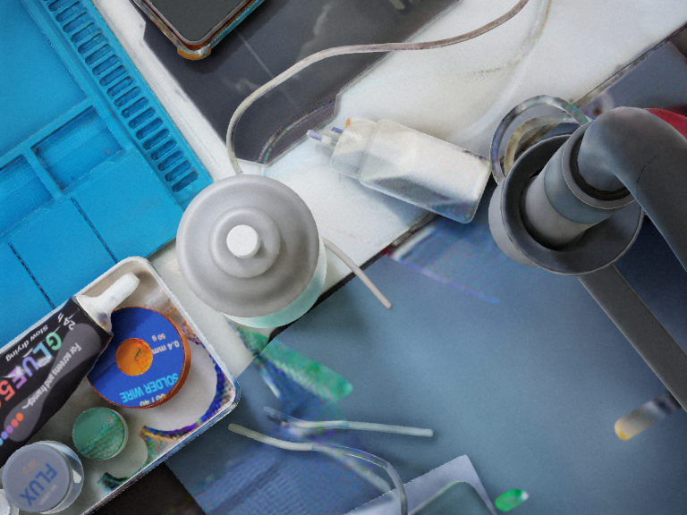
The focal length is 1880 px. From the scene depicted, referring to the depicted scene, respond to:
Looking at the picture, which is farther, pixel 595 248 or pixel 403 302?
pixel 403 302

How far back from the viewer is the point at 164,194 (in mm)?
1027

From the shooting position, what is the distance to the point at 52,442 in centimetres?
100.5

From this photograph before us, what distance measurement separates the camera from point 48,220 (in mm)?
1026

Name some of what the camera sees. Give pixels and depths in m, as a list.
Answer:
- green spray can (273, 249): 0.851 m

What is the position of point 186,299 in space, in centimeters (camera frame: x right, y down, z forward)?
(-8.6, 2.3, 103.1)

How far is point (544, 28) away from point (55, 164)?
0.280 meters

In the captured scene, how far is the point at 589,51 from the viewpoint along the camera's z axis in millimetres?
1038

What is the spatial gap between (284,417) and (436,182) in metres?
0.151

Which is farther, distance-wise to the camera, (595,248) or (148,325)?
(148,325)

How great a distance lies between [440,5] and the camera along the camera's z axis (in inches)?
40.88

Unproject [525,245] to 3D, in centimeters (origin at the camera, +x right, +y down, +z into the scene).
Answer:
(7.1, -0.5, 73.0)

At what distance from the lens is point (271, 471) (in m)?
1.022

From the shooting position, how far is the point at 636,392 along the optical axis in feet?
3.355

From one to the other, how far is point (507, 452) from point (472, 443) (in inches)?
0.77

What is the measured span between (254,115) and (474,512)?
24.8 cm

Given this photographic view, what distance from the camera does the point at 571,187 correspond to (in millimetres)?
607
